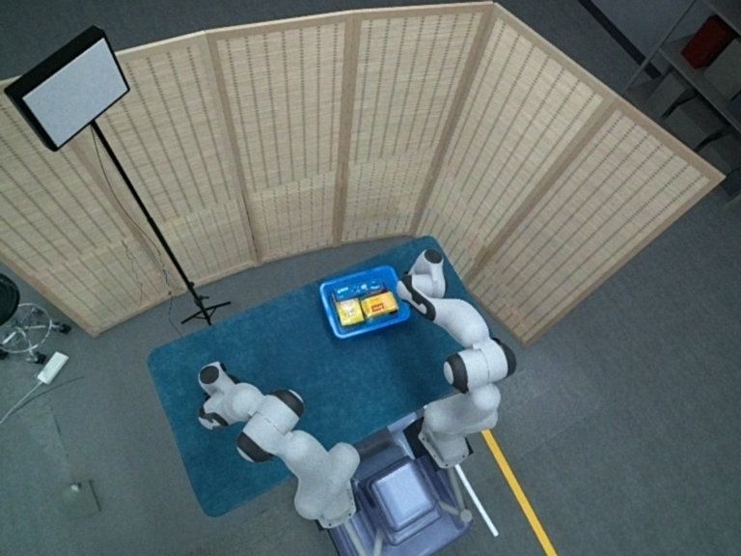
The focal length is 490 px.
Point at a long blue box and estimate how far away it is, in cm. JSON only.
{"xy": [375, 283], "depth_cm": 214.3}
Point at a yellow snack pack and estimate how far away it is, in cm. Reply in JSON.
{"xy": [371, 310], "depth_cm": 209.5}
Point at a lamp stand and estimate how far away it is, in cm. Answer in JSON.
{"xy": [60, 95], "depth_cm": 119.3}
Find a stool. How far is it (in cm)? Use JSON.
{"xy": [7, 301], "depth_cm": 231.9}
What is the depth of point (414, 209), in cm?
301.4
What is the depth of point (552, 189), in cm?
210.0
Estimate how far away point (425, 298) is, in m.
1.597
